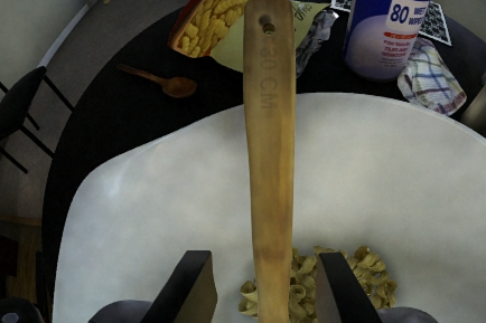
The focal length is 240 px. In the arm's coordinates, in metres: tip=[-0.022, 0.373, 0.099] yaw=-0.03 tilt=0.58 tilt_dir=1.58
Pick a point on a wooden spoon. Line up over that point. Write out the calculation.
Wooden spoon: at (268, 206)
Where the gripper would land: (270, 276)
Offset right in the picture ≈ -0.001 m
Offset up in the picture ≈ 0.034 m
Picture right, in the arm's axes = (cos(yaw), sin(yaw)) = (cos(-0.03), sin(-0.03)) = (1.000, -0.030)
Picture up, in the arm's axes = (-sin(yaw), cos(yaw)) = (0.030, 1.000)
Move = offset right × picture right + offset up × picture up = -0.001 × (1.000, -0.030) + 0.034 × (0.030, 1.000) = (0.000, 0.034) m
Goal = tip + move = (-0.022, 0.373) + (0.000, 0.034) = (-0.022, 0.407) m
Distance to move = √(0.000² + 0.034²) = 0.034 m
Already lined up (within 0.02 m)? 0.034 ≥ 0.02, so no
